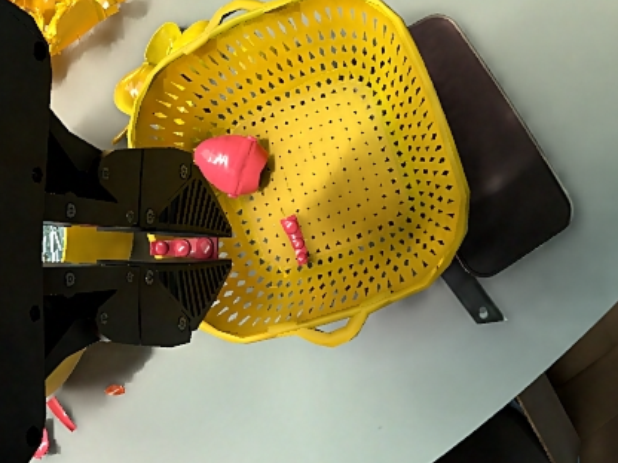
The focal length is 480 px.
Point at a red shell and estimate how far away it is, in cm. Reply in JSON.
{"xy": [231, 165], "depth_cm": 28.3}
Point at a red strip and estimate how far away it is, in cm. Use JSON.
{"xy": [196, 247], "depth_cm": 20.1}
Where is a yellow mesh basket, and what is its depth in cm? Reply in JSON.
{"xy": [143, 112], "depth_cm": 25.2}
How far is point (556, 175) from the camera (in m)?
0.294
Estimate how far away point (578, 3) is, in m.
0.313
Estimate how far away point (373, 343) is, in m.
0.304
